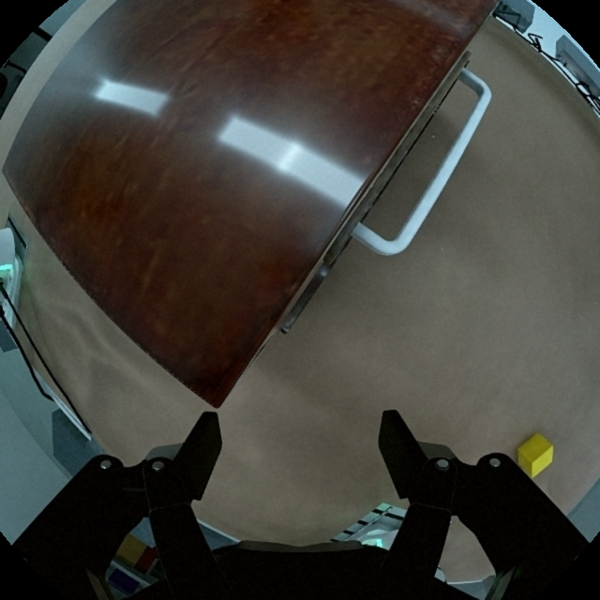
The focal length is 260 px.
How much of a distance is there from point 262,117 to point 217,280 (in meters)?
0.06

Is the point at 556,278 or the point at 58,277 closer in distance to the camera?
the point at 556,278

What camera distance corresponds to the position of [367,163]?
2.86 inches

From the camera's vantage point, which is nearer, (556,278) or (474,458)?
(556,278)

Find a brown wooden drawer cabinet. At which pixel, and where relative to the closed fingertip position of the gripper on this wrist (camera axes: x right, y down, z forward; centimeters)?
(233, 131), offset (-2.3, -11.7, -4.2)

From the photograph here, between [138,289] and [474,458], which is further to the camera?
[474,458]

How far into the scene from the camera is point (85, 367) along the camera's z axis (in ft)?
1.10

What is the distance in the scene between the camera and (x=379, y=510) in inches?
13.08

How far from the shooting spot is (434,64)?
6.4cm

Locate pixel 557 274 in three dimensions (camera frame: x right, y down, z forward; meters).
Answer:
(0.385, -0.039, 0.253)

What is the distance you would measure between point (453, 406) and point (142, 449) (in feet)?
1.63

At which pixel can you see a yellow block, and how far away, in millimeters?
(533, 455), 247 millimeters

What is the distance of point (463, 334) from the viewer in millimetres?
278

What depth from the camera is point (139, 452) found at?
13.64 inches

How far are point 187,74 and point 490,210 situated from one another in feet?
1.13

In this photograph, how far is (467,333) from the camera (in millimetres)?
278

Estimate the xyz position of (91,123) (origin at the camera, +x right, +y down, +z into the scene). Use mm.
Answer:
(-104, -88, 79)

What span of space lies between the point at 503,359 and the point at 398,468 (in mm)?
313

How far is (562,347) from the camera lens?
0.862 ft
